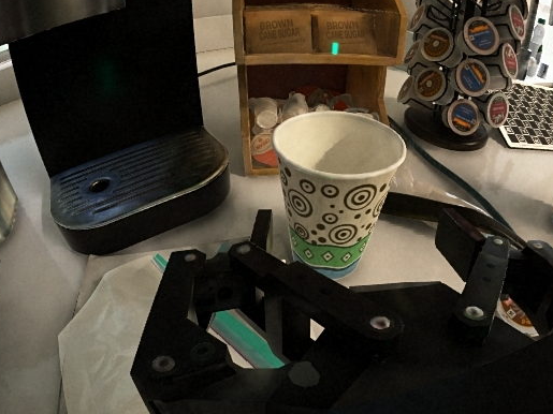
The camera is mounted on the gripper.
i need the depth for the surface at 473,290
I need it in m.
Approximately 0.078 meters.
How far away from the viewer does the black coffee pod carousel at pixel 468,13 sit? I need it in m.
Its depth is about 0.341 meters.
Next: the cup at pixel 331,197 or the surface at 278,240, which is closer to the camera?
The nearer one is the cup at pixel 331,197.
